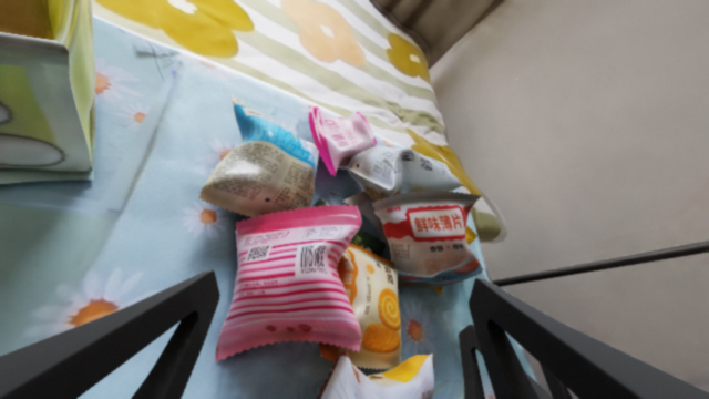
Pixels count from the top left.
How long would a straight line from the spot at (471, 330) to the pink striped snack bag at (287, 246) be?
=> They're about 15.0 cm apart.
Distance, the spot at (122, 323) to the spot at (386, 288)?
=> approx 22.3 cm
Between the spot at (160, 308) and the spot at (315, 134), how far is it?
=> 29.4 cm
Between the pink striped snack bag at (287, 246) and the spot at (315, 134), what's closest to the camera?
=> The closer one is the pink striped snack bag at (287, 246).
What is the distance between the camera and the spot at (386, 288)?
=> It's 26.4 cm away.
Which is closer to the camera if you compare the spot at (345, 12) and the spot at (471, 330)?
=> Should be the spot at (471, 330).
